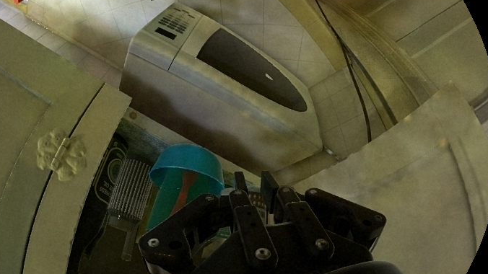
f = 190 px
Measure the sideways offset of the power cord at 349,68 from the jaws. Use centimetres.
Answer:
28.5 to the right
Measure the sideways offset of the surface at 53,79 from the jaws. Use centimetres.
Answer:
23.7 to the left
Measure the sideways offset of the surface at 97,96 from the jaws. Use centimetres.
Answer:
18.3 to the left
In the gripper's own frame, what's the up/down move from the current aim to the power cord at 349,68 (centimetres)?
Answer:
15.5 up
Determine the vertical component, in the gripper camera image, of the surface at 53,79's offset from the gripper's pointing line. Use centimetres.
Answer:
10.8 up
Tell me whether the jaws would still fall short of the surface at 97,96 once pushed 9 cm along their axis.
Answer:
no
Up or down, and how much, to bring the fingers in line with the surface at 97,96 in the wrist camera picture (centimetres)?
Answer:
8.0 up
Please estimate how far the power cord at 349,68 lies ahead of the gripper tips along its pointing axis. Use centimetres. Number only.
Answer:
22.9
